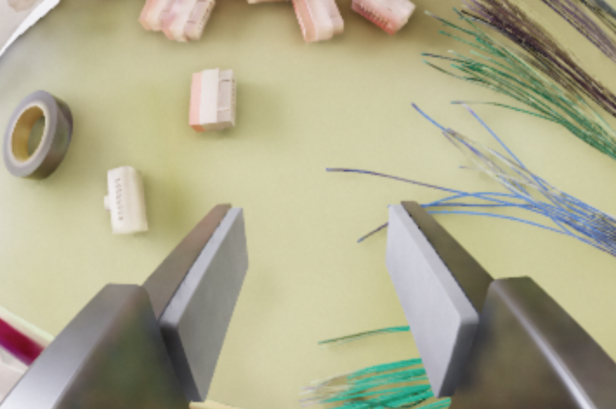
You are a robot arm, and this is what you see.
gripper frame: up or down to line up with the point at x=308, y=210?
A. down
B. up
A
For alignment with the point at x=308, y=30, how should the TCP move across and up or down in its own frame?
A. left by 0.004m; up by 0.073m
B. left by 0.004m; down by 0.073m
A
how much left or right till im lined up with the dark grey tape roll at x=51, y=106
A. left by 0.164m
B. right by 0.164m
A
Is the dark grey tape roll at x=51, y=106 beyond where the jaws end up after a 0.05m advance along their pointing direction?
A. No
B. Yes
B
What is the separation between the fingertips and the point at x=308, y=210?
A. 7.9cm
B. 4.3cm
A
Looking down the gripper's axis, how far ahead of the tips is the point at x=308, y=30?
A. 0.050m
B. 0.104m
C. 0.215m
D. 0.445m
B
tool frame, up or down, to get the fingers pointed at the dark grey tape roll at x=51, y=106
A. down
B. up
B
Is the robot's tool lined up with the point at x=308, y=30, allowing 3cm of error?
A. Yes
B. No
B
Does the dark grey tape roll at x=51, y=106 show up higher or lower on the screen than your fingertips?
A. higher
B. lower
A
